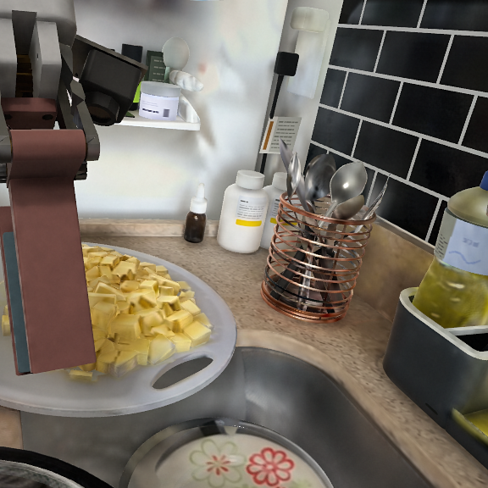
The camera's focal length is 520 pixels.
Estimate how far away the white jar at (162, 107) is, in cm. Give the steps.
Real size ≈ 5.1 cm
Opposite edges: (139, 104), (176, 110)
Size in the image = √((176 - 139)² + (110 - 104)²) = 37 px
Distance from the camera = focal length · real size / size in the image = 520 · 5.1 / 37 = 71.7 cm
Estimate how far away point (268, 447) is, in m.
0.553
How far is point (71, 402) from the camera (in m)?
0.408
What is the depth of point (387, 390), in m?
0.497
